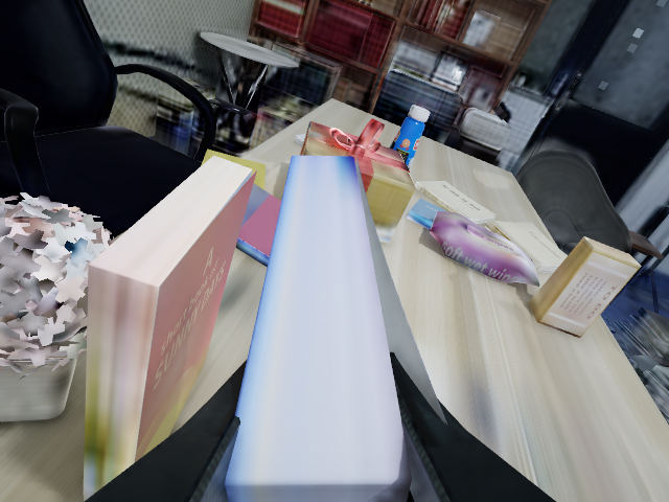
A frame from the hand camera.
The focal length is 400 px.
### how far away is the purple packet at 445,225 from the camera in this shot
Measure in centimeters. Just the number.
77.6

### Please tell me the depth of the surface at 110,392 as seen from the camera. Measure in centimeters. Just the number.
20.5

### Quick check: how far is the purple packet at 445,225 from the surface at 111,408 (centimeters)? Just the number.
66.9

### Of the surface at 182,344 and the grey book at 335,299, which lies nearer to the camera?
grey book at 335,299

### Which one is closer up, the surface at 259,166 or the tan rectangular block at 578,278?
tan rectangular block at 578,278

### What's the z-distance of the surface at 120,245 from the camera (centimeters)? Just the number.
17.9

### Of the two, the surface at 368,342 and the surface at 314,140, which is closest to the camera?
surface at 368,342

